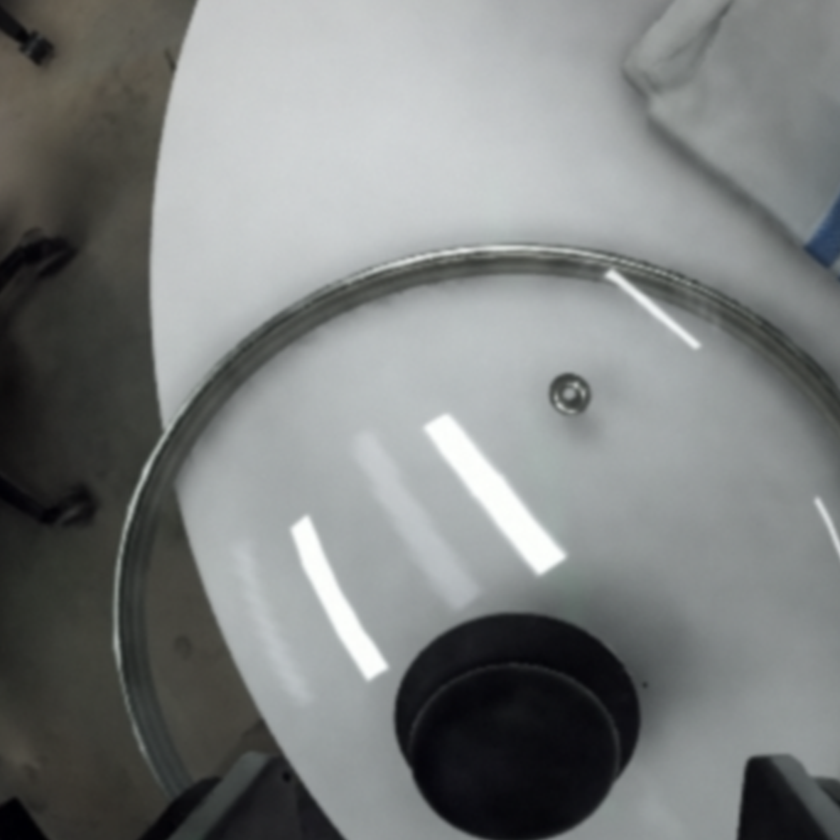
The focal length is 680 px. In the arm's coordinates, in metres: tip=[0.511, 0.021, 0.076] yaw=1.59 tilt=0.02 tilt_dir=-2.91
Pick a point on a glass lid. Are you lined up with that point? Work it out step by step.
Glass lid: at (696, 602)
Spot straight below the gripper: (517, 739)
Offset right in the picture: about 0.042 m
Offset up in the picture: about 0.020 m
Picture right, in the arm's axes = (cos(yaw), sin(yaw)) = (cos(1.59), sin(1.59)) = (-0.019, 1.000)
Picture up, in the arm's axes = (-sin(yaw), cos(yaw)) = (-1.000, -0.019)
Move = offset right * picture right + offset up * picture up = 0.042 * (-0.019, 1.000) + 0.020 * (-1.000, -0.019) = (-0.021, 0.042) m
Target = tip + move = (0.511, 0.021) + (-0.021, 0.042) = (0.490, 0.063) m
Length of the move = sqrt((-0.021)^2 + 0.042^2) = 0.047 m
Lined up (within 0.02 m)? 0.047 >= 0.02, so no
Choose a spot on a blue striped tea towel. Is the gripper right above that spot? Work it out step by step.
Blue striped tea towel: at (838, 42)
Spot straight below the gripper: (517, 739)
Offset right in the picture: about 0.107 m
Offset up in the picture: about 0.186 m
Picture right, in the arm's axes = (cos(yaw), sin(yaw)) = (cos(1.59), sin(1.59)) = (-0.019, 1.000)
Picture up, in the arm's axes = (-sin(yaw), cos(yaw)) = (-1.000, -0.019)
Move = offset right * picture right + offset up * picture up = 0.107 * (-0.019, 1.000) + 0.186 * (-1.000, -0.019) = (-0.188, 0.103) m
Target = tip + move = (0.511, 0.021) + (-0.188, 0.103) = (0.323, 0.124) m
Length of the move = sqrt((-0.188)^2 + 0.103^2) = 0.214 m
Lined up (within 0.02 m)? 0.214 >= 0.02, so no
